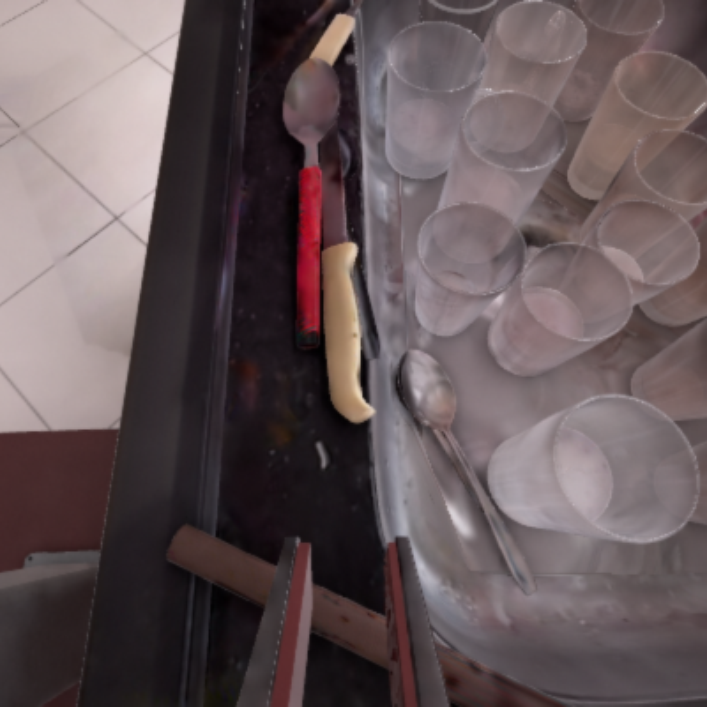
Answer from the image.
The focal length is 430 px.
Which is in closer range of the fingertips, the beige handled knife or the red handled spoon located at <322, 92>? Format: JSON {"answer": "beige handled knife"}
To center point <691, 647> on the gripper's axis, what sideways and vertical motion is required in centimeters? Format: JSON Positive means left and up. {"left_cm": -19.5, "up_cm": -14.4}
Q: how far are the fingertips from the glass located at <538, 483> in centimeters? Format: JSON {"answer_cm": 15.1}
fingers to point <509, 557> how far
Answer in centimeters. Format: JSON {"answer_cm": 23.2}
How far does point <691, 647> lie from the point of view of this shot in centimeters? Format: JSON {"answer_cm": 24.6}
